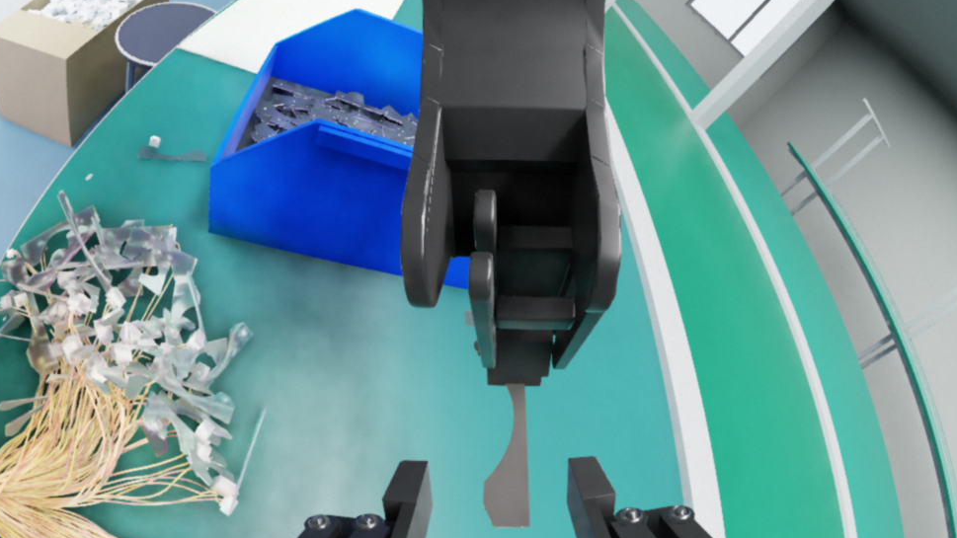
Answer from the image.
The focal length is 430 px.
[request] Distance of the spot at 737,349 from the gripper fingertips in millimetres? Leave out the unit.
[reply] 435
[request] Is the spot at 350,102 to your left, gripper-wise?
[reply] Yes.
[request] Robot, how far up or down in your own frame do you need to shift to line up with the spot at 350,102 in millimetres?
[reply] up 157
[request] In the direction the gripper is pointing, how far off is the spot at 350,102 in millimetres? Leave out the unit.
[reply] 171
